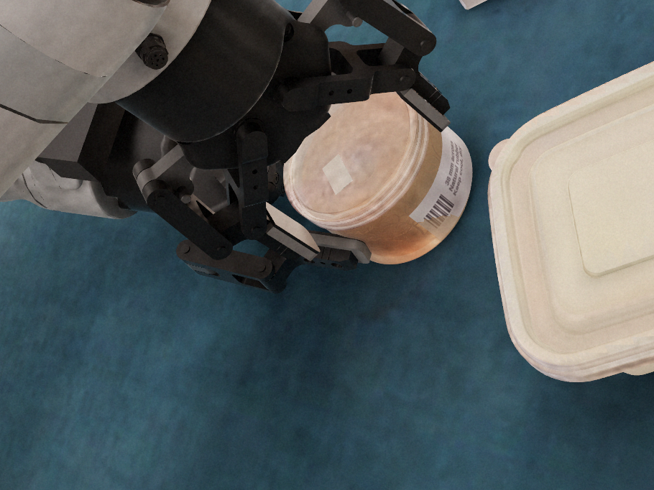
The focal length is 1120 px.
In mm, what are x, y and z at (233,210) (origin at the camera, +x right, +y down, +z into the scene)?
(-45, -17, 544)

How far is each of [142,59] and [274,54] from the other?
6.8cm

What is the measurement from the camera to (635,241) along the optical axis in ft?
1.461

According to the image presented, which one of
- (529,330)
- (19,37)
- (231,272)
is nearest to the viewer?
(19,37)

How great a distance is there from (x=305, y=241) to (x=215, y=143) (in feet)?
0.284

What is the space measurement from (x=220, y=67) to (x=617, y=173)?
16.8 centimetres

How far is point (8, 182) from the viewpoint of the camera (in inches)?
13.20

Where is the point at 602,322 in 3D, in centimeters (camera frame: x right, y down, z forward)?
(10.9, 3.1, 44.6)

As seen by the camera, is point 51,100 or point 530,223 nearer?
point 51,100

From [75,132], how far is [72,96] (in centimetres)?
27.4

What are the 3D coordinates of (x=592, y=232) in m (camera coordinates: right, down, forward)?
(0.109, -0.005, 0.459)

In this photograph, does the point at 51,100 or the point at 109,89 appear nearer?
the point at 51,100

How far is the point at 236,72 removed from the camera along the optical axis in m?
0.447

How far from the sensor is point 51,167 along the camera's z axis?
1.962 feet

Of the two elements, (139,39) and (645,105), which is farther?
(645,105)

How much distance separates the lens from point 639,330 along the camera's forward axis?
437 mm

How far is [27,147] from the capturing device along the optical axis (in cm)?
32.5

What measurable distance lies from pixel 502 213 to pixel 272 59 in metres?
0.122

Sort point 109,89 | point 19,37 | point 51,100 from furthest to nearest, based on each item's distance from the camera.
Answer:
point 109,89
point 51,100
point 19,37

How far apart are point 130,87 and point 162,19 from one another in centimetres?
3.1

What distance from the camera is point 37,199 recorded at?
2.188ft

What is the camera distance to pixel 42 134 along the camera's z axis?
32.5 centimetres

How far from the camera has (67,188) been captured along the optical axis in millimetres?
642
